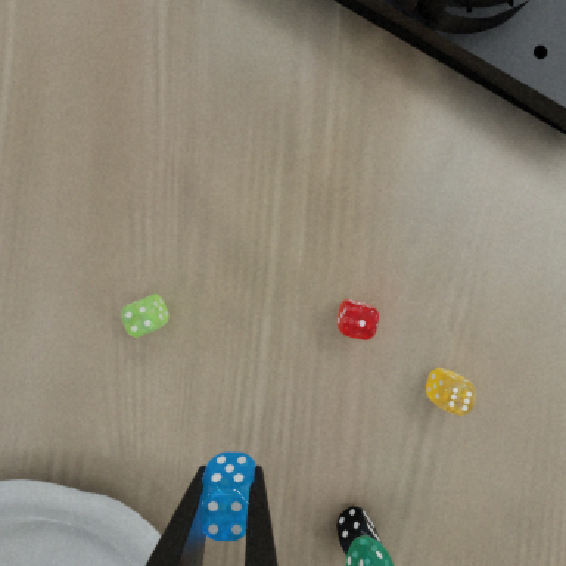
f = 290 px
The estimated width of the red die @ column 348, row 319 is 17 millimeters.
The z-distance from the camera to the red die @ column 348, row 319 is 120 millimeters.
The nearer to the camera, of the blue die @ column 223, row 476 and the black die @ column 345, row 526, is the blue die.
